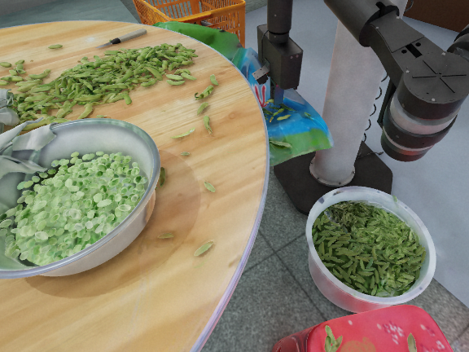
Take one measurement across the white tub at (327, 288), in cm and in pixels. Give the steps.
Real size ≈ 40.5 cm
Opposite edges: (308, 259), (429, 233)
Size in pixels = √((429 − 308)² + (259 − 233)²) = 124 px
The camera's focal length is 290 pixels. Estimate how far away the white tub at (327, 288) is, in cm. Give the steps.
Distance = focal length × real size ÷ size in pixels = 290 × 40.5 ÷ 124 = 94.7 cm
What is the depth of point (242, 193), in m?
0.444
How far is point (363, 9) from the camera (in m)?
0.372
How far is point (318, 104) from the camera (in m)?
1.785
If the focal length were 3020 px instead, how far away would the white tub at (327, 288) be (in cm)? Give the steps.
Distance = focal length × real size ÷ size in pixels = 3020 × 40.5 ÷ 124 = 986.4 cm
